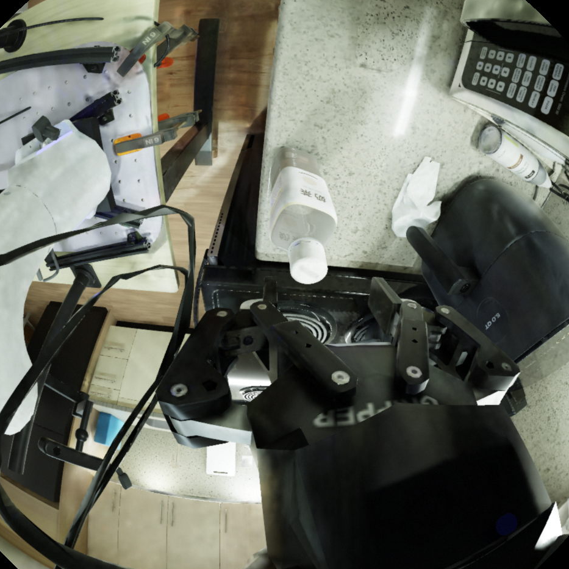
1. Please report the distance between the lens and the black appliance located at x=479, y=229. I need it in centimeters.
31.1
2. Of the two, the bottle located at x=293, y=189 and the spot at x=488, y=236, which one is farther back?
spot at x=488, y=236
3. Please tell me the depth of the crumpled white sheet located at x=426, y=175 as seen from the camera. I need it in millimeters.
348
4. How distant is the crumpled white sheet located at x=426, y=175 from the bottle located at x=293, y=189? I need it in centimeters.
25.5
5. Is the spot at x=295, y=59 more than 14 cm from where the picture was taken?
Yes.
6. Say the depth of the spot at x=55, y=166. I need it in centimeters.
22.4
